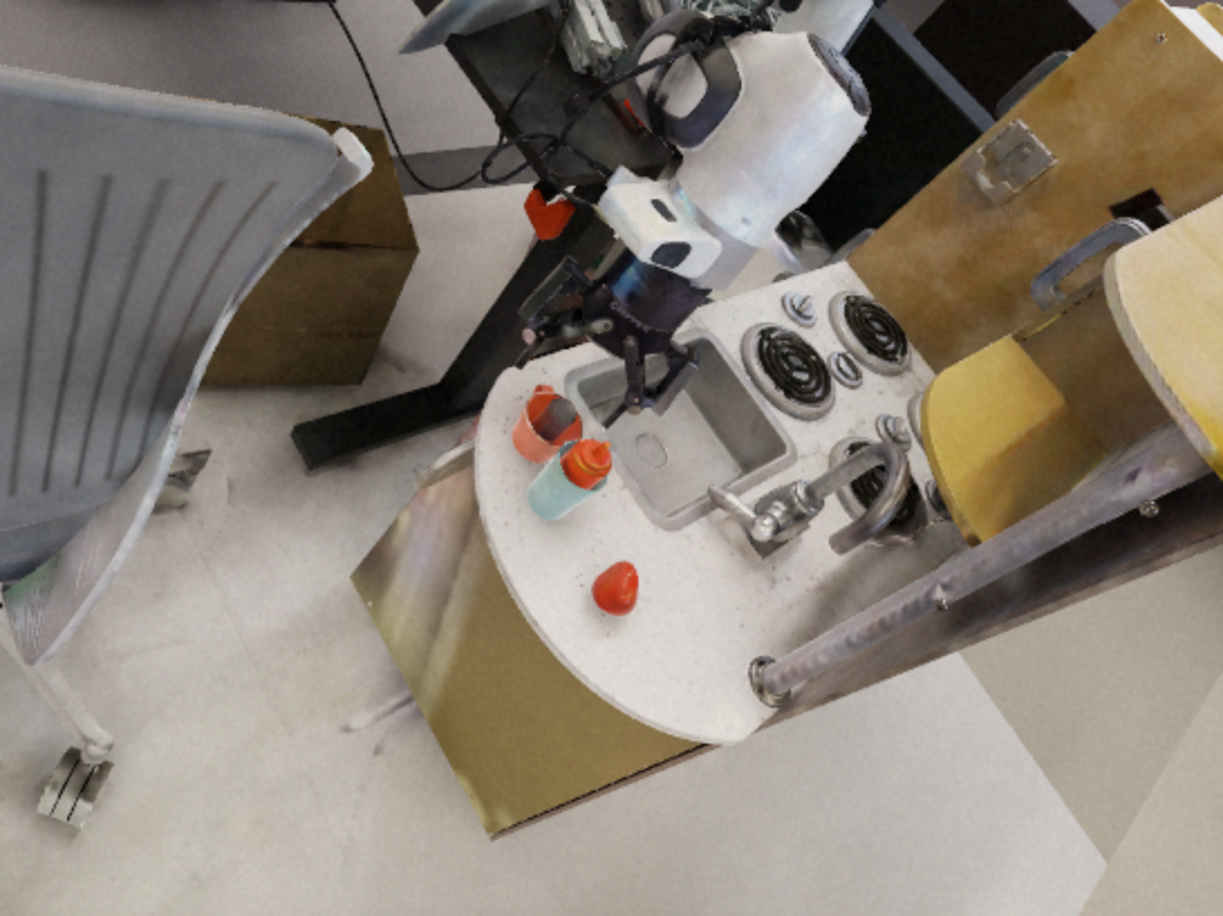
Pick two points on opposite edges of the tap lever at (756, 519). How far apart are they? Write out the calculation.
Actual size ≈ 6.8 cm
Edge pixels: (714, 503), (783, 530)
Apparent size = √((783 − 714)² + (530 − 503)²) = 74 px
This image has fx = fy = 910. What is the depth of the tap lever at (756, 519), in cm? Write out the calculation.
Depth = focal length × actual size / apparent size = 910 × 6.8 / 74 = 83.6 cm
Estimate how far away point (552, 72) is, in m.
0.93
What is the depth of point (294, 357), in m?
1.36
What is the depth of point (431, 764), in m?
1.20
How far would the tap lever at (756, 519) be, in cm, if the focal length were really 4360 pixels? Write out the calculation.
Depth = focal length × actual size / apparent size = 4360 × 6.8 / 74 = 400.6 cm
